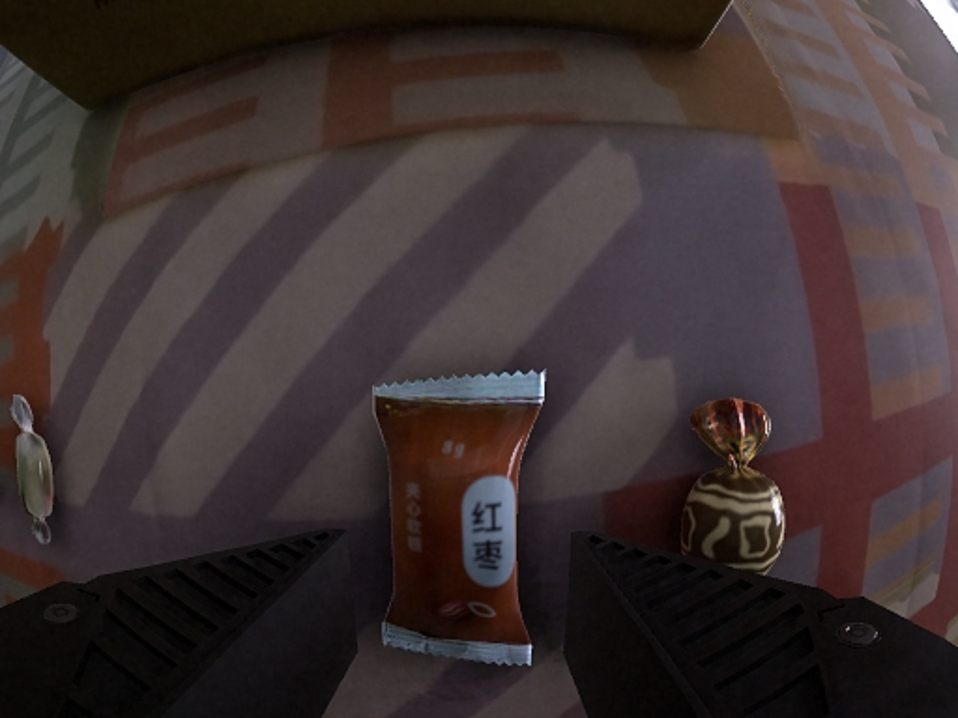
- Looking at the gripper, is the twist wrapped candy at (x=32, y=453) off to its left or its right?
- left
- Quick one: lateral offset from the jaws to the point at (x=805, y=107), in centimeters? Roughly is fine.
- right 12 cm
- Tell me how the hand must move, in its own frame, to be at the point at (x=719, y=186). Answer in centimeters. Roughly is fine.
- right 7 cm / up 9 cm / forward 2 cm
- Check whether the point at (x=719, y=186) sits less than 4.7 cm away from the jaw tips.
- no
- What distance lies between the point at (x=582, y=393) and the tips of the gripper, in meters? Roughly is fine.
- 0.05 m
